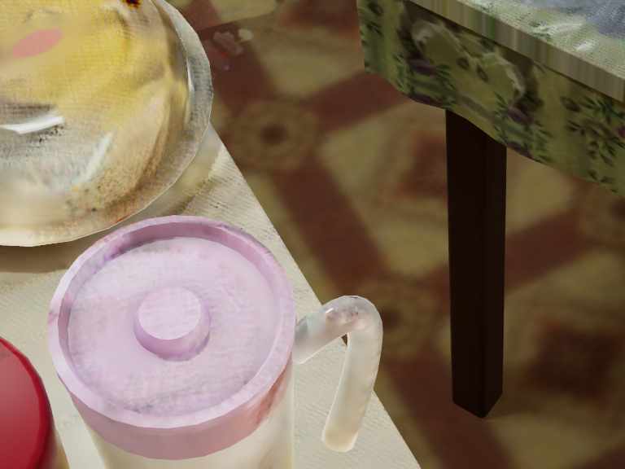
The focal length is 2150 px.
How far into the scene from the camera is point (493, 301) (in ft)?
6.53

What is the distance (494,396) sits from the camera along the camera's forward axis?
214.1 centimetres

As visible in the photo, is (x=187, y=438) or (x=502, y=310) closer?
(x=187, y=438)

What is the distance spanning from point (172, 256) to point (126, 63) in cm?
27.1

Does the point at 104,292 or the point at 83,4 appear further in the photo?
the point at 83,4

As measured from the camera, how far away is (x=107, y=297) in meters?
1.04

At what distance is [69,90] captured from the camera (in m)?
1.28

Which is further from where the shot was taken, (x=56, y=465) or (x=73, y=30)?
(x=73, y=30)

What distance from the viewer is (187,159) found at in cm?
131.3

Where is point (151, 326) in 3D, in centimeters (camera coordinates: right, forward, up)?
(-7.6, 102.2, -4.4)

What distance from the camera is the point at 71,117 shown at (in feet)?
4.18

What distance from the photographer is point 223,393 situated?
39.76 inches

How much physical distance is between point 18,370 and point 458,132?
2.608 feet

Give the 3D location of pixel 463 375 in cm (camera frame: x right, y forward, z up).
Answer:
(14.8, 210.0, -13.8)

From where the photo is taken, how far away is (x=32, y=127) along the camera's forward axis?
1272 millimetres

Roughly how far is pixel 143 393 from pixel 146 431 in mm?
21

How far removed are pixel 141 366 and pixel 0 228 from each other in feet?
0.98
